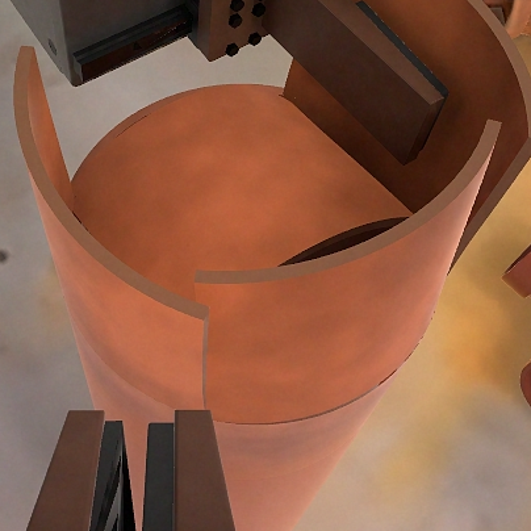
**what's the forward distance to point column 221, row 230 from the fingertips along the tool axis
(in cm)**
12.1

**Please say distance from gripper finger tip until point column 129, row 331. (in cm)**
8.2

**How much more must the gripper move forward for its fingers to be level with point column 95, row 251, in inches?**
2.7

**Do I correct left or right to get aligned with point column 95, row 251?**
left

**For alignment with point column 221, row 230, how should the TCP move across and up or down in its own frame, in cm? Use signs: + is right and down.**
[+1.6, +1.1]

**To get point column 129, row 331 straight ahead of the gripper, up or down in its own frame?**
down

